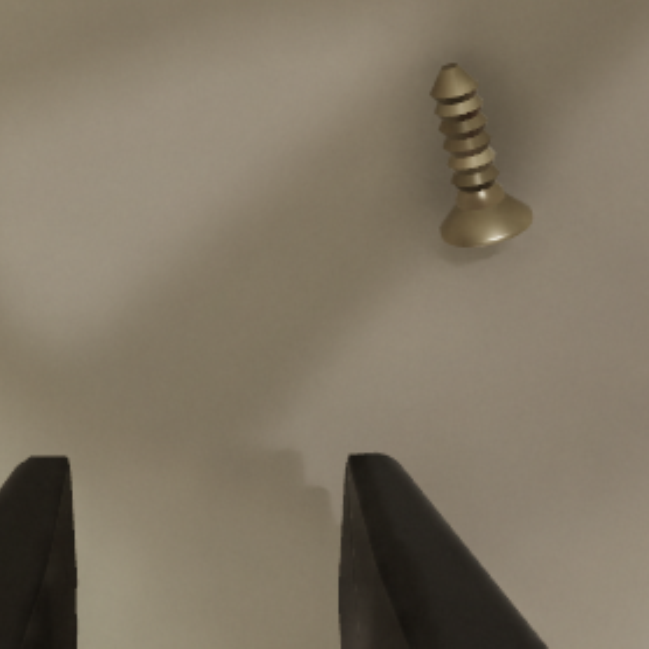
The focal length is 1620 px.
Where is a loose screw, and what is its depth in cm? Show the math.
Location: (484, 215)
Endpoints: (431, 91), (494, 243)
Size in pixels = √((494 − 431)² + (243 − 91)²) = 165 px
Actual size ≈ 1.4 cm
Distance = focal length × actual size ÷ size in pixels = 1620 × 1.4 ÷ 165 = 13.7 cm
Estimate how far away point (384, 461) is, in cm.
10.4
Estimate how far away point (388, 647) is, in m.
0.09
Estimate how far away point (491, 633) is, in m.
0.08
